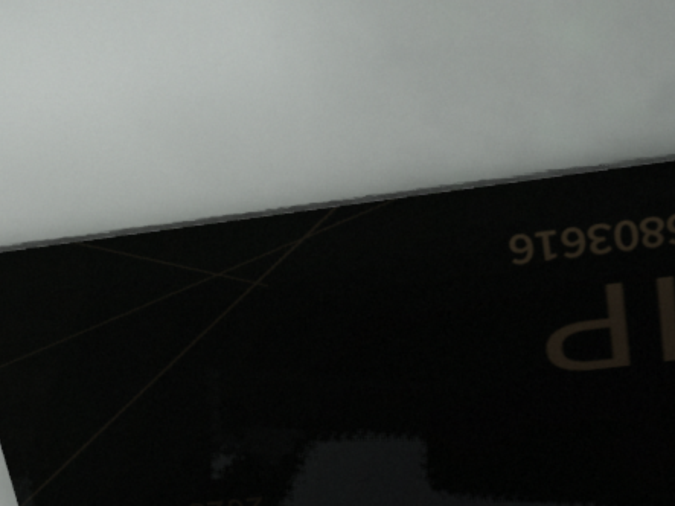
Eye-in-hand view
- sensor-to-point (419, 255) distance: 9.8 cm.
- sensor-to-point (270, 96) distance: 9.6 cm.
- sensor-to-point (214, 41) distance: 9.5 cm.
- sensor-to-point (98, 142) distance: 9.9 cm.
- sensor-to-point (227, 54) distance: 9.5 cm.
